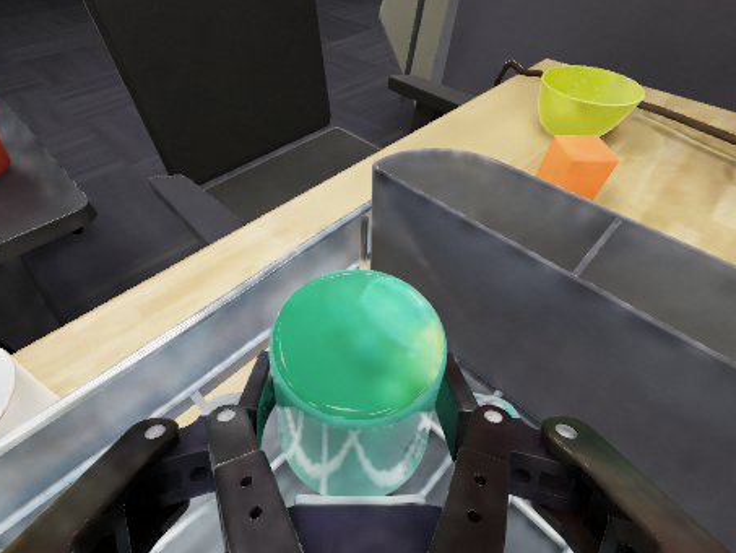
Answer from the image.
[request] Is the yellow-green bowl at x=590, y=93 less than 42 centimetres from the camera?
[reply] Nope.
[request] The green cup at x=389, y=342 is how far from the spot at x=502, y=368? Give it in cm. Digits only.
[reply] 9.8
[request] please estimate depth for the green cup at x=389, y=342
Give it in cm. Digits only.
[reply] 11.4
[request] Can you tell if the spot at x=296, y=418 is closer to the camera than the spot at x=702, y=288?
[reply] Yep.
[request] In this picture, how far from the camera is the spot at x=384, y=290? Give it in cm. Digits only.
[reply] 12.7
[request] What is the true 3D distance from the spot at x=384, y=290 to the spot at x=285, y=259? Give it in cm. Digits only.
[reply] 6.3
